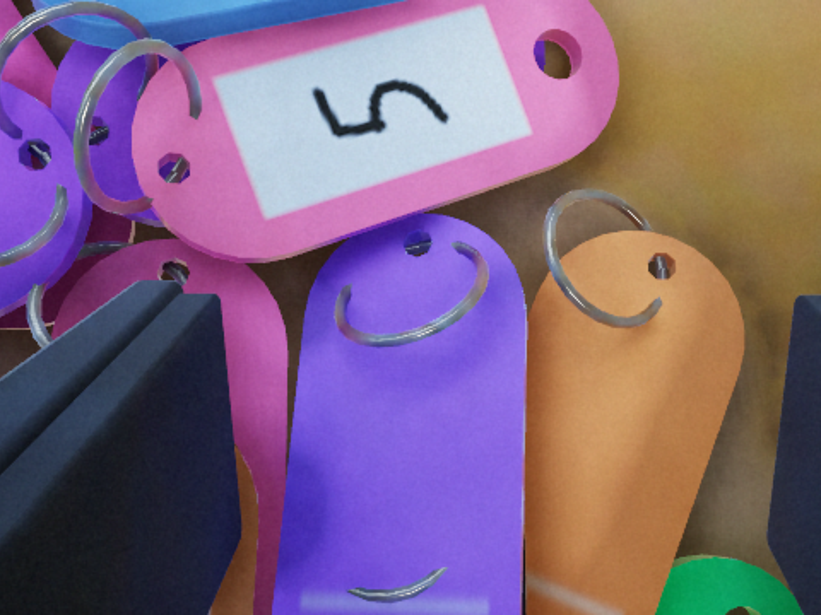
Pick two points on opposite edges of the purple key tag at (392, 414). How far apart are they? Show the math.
Real size ~ 2.1 cm
Edges: (294, 413), (524, 417)
Size in the image = sqrt((524 - 294)**2 + (417 - 413)**2) = 230 px
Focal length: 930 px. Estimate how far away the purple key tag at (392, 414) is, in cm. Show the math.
Depth = focal length * real size / size in the image = 930 * 2.1 / 230 = 8.5 cm
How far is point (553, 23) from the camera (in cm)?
9.5
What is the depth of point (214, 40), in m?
0.085
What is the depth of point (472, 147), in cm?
9.1
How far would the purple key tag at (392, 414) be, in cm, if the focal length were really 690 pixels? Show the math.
Depth = focal length * real size / size in the image = 690 * 2.1 / 230 = 6.3 cm
